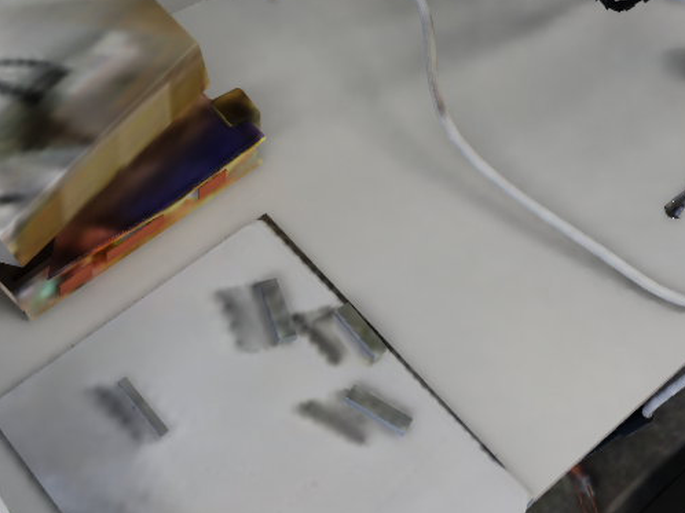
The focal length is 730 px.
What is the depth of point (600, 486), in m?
1.510
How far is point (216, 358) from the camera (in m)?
0.593
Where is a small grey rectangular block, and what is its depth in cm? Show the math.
Location: (277, 307)
Edges: (266, 280), (288, 342)
Apparent span = √((288 − 266)² + (342 − 280)²) = 66 px
Actual span ≈ 5.7 cm
Distance = focal length × actual span ÷ apparent span = 730 × 5.7 ÷ 66 = 63.0 cm
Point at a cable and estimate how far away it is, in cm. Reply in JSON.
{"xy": [429, 50], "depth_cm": 68.1}
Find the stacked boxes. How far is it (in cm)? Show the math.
Location: (175, 169)
Edges: (2, 288), (258, 110)
Apparent span = √((258 − 2)² + (288 − 110)²) = 312 px
Actual span ≈ 25.7 cm
Distance = focal length × actual span ÷ apparent span = 730 × 25.7 ÷ 312 = 60.1 cm
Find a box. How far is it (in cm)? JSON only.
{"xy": [41, 105], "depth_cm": 56.7}
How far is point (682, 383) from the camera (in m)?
0.775
